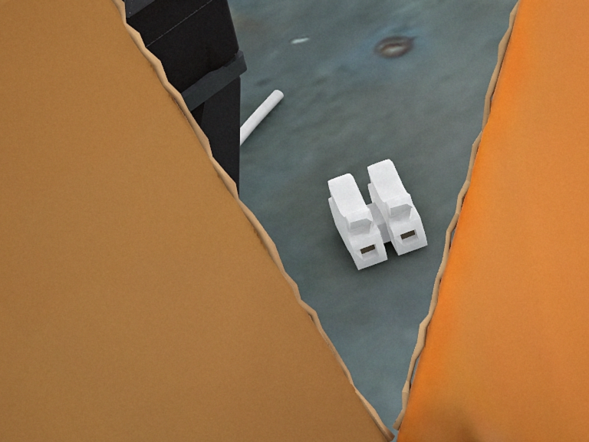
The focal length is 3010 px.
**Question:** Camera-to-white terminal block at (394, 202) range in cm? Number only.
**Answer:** 67.7

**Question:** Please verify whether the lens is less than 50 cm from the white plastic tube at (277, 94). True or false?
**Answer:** False.

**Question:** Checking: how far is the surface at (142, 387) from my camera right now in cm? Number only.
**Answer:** 36.6

